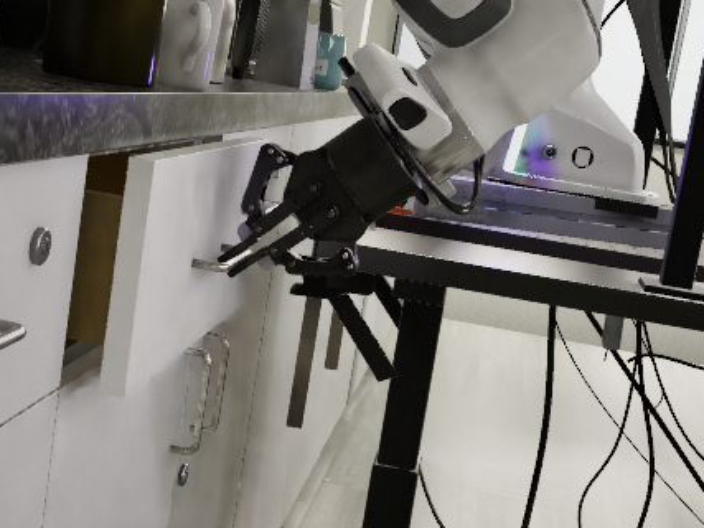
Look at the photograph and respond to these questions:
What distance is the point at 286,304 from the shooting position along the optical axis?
1.835 m

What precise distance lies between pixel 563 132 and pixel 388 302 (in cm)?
35.2

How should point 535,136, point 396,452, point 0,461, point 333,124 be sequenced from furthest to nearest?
point 333,124 → point 396,452 → point 535,136 → point 0,461

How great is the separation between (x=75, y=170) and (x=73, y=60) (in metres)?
0.158

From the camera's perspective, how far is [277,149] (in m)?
1.024

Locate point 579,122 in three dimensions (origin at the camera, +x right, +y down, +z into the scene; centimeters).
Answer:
(24.2, -15.0, 134.9)

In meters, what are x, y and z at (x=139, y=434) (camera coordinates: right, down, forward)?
(-0.189, 0.152, 1.119)

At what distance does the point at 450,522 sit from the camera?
8.959ft

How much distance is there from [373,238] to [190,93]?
0.800ft

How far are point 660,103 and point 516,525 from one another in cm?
151.4

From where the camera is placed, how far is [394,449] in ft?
4.745

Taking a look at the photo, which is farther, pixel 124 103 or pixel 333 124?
pixel 333 124

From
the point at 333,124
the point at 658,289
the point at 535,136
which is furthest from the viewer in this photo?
the point at 333,124

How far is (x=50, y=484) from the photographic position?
0.892 metres

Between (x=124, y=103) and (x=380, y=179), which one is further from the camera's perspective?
(x=380, y=179)

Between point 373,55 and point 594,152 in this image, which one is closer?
point 373,55

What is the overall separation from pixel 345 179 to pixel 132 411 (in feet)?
0.920

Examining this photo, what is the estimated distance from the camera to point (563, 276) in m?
1.147

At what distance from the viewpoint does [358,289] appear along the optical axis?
1.305 m

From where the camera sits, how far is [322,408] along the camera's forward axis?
257.2cm

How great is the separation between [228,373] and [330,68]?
608mm

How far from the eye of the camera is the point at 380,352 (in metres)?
1.317

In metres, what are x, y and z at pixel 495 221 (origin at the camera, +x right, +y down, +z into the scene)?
(0.150, -0.044, 1.319)
